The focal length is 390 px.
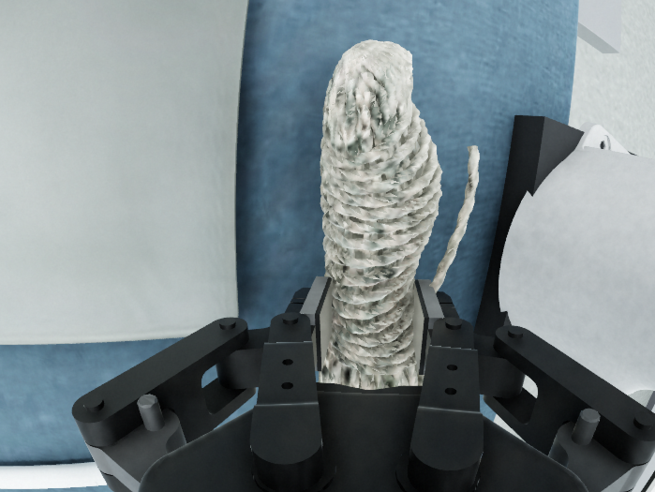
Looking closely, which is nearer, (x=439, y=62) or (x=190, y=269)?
(x=190, y=269)

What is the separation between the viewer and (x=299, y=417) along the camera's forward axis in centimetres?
6.4

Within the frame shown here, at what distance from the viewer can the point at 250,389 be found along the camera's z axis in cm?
11.5

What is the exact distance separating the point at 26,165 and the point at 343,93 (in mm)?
129

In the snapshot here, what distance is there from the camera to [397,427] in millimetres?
71

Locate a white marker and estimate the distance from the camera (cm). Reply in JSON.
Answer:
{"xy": [40, 472], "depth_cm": 15.8}

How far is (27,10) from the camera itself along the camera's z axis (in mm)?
103

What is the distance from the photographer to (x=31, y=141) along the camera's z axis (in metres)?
0.120

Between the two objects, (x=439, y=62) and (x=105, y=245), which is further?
(x=439, y=62)

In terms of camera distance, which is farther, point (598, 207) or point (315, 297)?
point (598, 207)

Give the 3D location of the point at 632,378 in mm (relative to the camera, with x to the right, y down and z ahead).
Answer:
(165, 74, 157)

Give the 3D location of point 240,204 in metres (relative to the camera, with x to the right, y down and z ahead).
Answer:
(-0.040, -0.019, 0.175)

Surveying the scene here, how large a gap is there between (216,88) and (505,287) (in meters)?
0.189

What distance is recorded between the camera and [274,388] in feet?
0.248

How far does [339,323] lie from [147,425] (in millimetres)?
89

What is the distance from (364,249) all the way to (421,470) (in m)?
0.089

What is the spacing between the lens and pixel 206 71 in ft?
0.454

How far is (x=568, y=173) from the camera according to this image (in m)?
0.196
